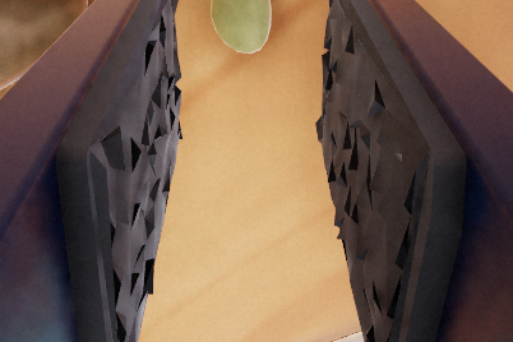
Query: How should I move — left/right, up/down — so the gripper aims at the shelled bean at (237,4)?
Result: 0.2 centimetres to the left / 0.5 centimetres up
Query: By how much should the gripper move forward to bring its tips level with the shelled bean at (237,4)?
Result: 1.1 centimetres
